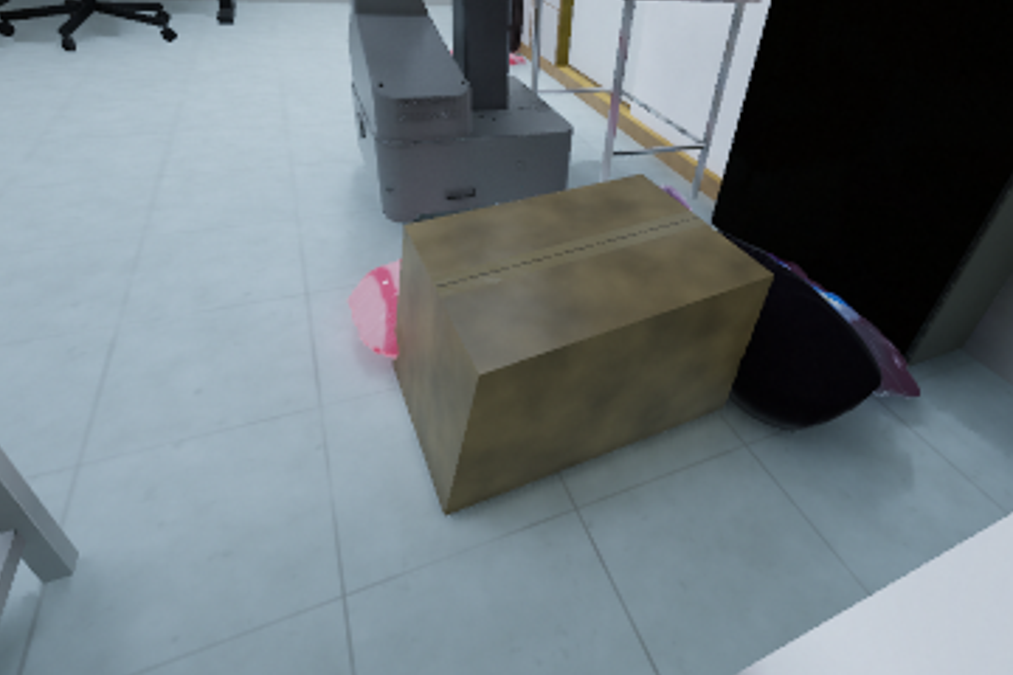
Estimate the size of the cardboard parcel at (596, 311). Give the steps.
True size ≈ 60.6 cm
Endpoints: (397, 380), (751, 258)
Apparent size = √((751 - 397)² + (380 - 258)²) = 374 px
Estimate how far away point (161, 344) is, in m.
1.004
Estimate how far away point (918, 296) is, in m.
1.045
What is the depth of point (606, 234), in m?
0.923
